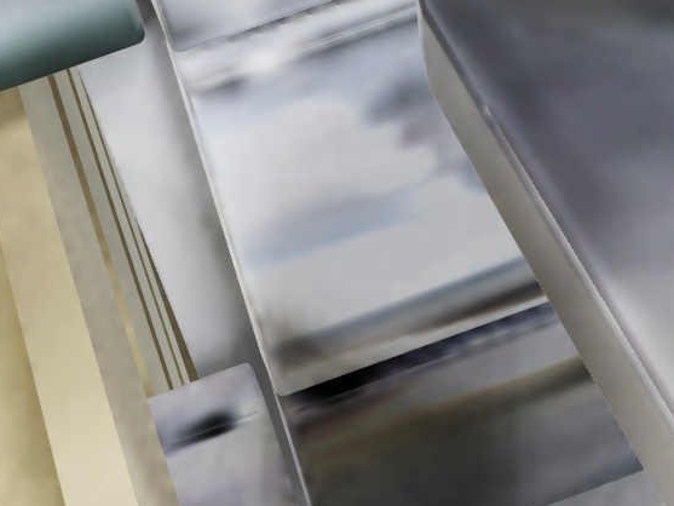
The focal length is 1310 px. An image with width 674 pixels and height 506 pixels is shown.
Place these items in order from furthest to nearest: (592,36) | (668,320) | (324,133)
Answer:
(324,133) > (592,36) > (668,320)

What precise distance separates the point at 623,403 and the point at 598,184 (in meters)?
0.025

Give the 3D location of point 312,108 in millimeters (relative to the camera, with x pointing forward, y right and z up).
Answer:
(292, -5, 32)

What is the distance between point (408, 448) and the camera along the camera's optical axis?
17.03 inches

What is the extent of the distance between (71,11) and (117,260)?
23.5 cm

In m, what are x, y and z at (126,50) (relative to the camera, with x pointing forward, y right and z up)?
(0.299, -0.049, 0.047)

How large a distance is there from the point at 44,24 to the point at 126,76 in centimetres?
4.4

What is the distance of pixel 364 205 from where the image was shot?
32.7 centimetres

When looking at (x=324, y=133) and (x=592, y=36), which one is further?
(x=324, y=133)

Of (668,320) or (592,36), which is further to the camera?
(592,36)

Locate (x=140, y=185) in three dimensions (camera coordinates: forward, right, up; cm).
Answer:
(33.8, -5.1, 1.7)

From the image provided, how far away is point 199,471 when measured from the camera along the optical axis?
15.92 inches

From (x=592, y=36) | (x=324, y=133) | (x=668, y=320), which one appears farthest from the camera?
(x=324, y=133)

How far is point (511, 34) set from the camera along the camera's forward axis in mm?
169

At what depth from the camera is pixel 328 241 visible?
0.334m

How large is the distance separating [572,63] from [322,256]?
0.582 ft

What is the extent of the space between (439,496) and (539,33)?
0.323 metres

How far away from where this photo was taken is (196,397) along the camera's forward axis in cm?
39.5

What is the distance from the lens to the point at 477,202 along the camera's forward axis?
343 mm

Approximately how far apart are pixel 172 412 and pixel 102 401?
0.140 meters

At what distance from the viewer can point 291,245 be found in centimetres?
32.9

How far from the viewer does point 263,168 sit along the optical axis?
30.3cm
